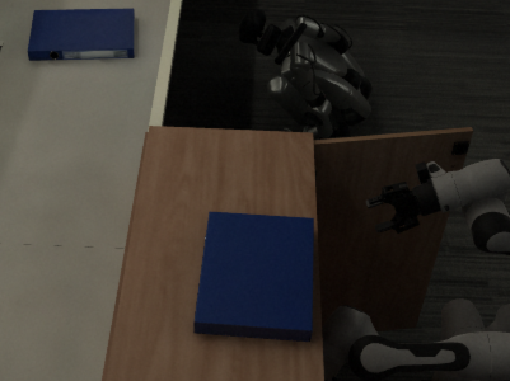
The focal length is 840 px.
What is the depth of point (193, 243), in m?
1.840
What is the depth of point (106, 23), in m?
2.632
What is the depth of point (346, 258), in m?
2.464
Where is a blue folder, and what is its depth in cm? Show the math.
Location: (252, 252)
Edges: (201, 272), (312, 280)
Apparent size = sqrt((312 - 201)^2 + (280 - 272)^2) = 111 px
Actual size ≈ 22.9 cm
Distance from the camera = focal length * actual size / apparent size = 840 * 22.9 / 111 = 173.3 cm
